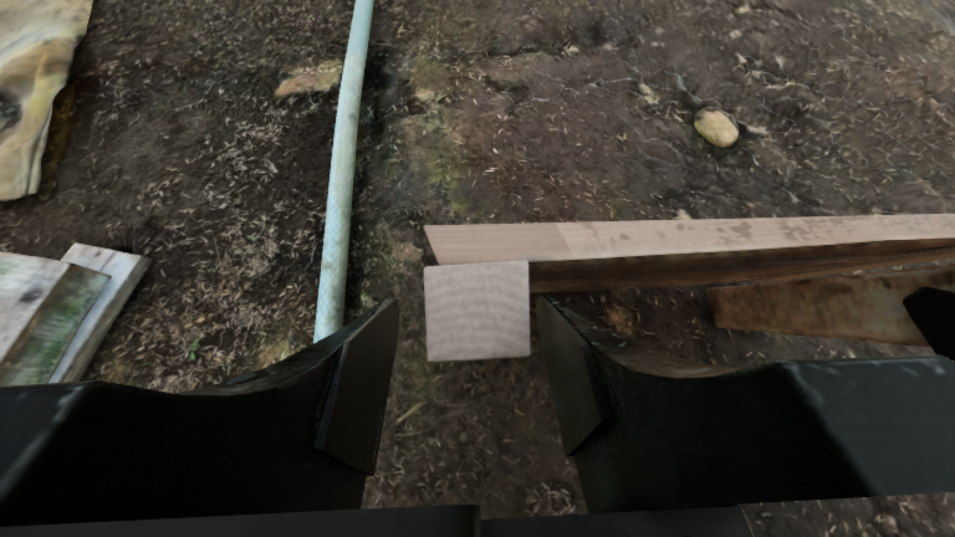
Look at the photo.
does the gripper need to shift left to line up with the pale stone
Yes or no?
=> no
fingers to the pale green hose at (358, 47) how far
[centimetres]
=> 41.9
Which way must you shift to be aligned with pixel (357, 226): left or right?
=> left
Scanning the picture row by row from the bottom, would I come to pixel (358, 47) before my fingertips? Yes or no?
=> no
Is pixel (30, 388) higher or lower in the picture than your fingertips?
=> lower
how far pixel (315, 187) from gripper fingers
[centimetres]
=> 32.8
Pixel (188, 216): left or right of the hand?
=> left
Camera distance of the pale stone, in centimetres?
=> 39.4
